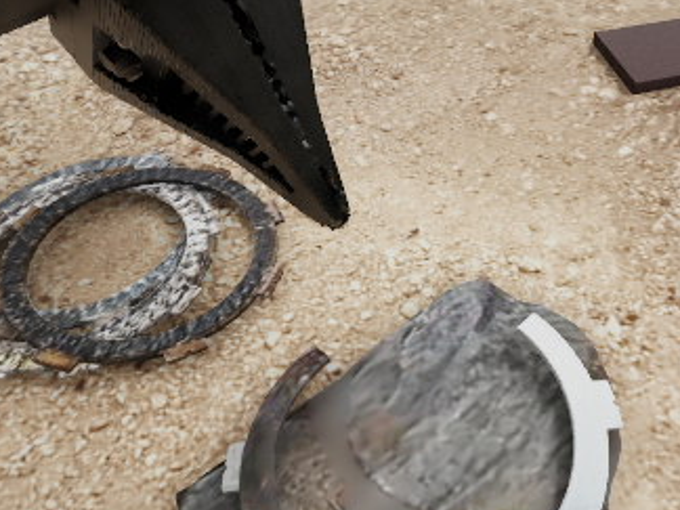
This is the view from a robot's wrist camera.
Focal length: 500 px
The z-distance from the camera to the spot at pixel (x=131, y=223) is twenty-nine centimetres.
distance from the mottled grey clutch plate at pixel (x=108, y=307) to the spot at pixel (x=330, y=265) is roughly ten centimetres
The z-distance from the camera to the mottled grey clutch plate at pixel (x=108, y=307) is twenty-five centimetres.
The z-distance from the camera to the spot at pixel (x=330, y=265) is twenty-five centimetres.
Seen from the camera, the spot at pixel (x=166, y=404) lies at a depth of twenty-two centimetres.
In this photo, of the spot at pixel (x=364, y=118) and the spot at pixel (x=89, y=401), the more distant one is the spot at pixel (x=364, y=118).
